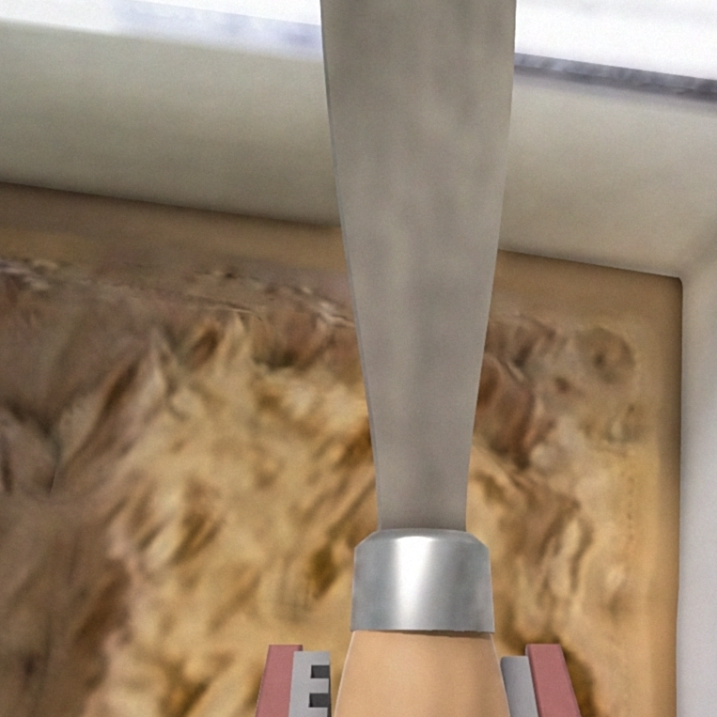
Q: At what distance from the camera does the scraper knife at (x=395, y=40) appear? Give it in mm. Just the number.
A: 131
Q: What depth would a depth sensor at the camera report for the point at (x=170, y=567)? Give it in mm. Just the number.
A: 249
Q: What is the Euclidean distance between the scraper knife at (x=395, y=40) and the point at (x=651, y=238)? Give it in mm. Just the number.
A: 140
